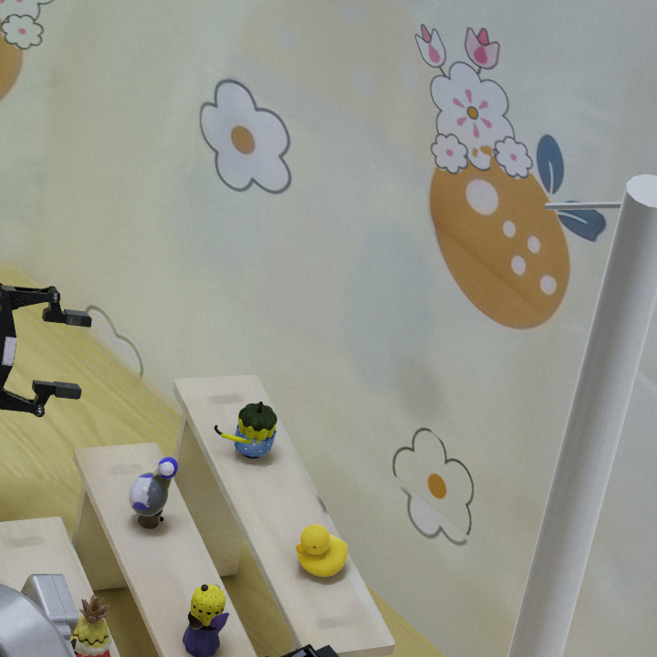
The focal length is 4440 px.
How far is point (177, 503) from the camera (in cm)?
313.6
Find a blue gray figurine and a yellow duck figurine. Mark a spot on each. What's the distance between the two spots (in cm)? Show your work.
Blue gray figurine: pixel (153, 489), depth ≈ 308.5 cm
Yellow duck figurine: pixel (314, 539), depth ≈ 298.2 cm
Offset across the image ≈ 11.0 cm
Depth offset = 308.5 - 298.2 = 10.3 cm
Total distance = sqrt(offset across the image^2 + depth offset^2) = sqrt(11.0^2 + 10.3^2) = 15.1 cm
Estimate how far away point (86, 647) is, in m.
3.058
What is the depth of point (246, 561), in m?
3.272
